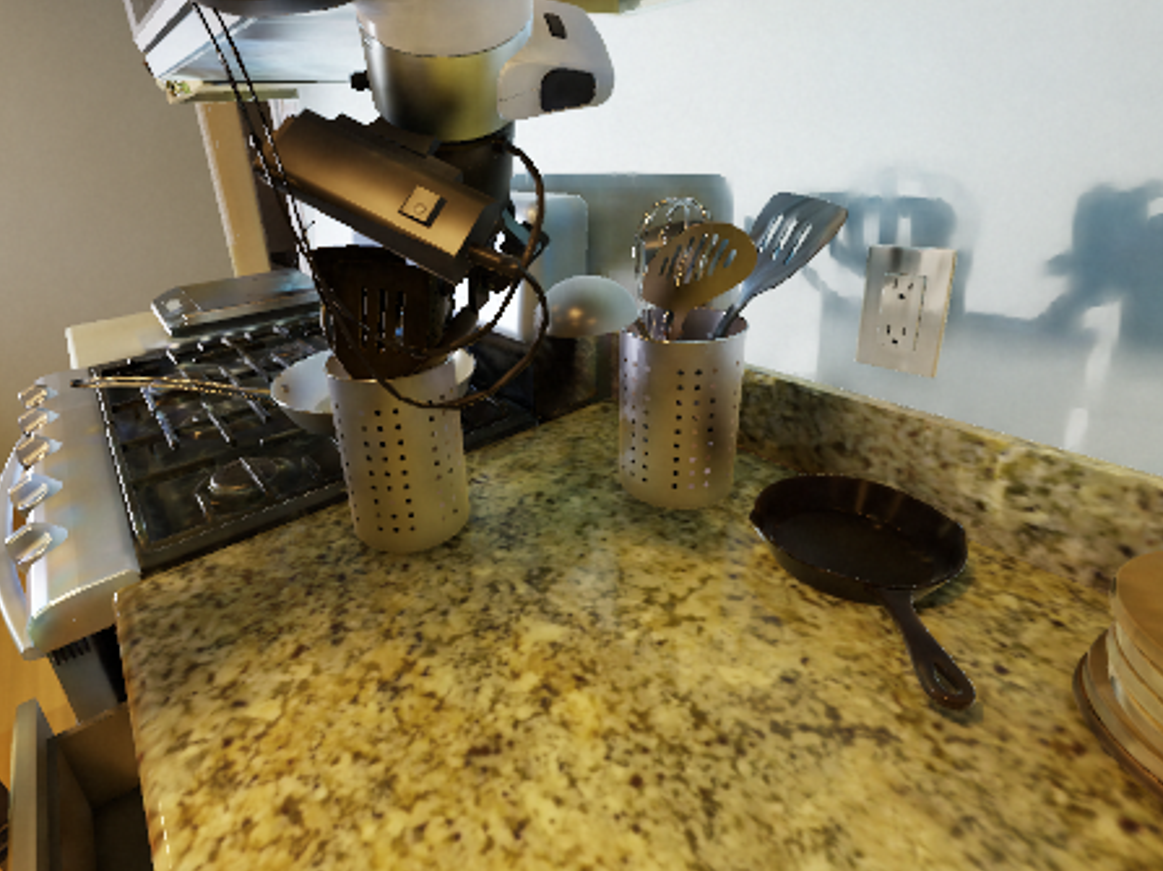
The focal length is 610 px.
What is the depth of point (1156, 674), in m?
0.33
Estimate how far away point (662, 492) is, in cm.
60.4
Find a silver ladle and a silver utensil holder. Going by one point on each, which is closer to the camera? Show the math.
Silver ladle: at (591, 308), depth ≈ 49.1 cm
Silver utensil holder: at (701, 492), depth ≈ 59.8 cm
Comparison: 49.1 < 59.8
Closer: silver ladle
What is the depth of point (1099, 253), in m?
0.43
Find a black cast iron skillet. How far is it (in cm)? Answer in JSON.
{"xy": [898, 562], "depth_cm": 51.2}
